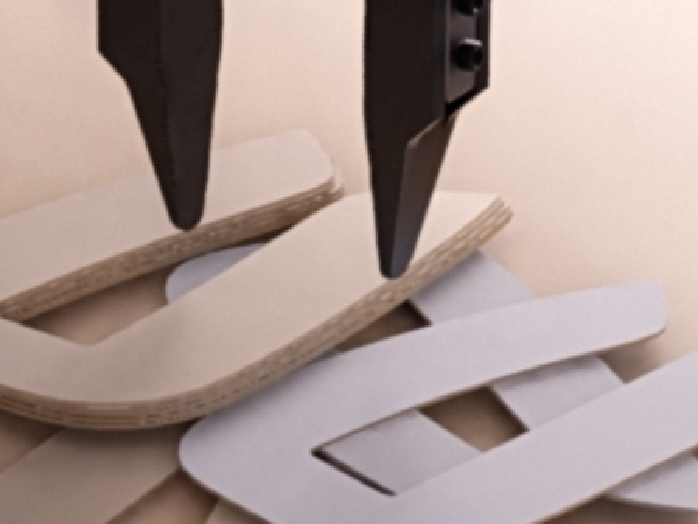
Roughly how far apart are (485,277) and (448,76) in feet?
0.25

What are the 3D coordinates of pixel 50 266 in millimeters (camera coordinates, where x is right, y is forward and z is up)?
(-52, 1067, -1)

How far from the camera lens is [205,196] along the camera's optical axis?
3.607 feet

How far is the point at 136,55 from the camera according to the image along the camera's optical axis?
41.03 inches

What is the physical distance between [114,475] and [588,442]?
0.263ft

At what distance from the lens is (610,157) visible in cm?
114.4

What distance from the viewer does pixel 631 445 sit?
3.347ft

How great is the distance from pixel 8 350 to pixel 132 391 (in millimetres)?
27

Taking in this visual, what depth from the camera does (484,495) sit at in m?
1.00

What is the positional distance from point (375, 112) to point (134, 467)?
2.84 inches

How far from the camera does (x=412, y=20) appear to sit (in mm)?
1010

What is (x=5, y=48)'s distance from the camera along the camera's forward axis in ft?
3.84

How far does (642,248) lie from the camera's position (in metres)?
1.11

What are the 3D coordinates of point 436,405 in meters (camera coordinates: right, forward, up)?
(0.015, 1.045, -0.025)

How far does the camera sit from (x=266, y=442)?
1016 millimetres

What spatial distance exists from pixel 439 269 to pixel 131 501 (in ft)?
0.33

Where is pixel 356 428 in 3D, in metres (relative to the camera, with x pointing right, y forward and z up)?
(0.001, 1.022, -0.028)

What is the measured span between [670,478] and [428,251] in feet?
0.28
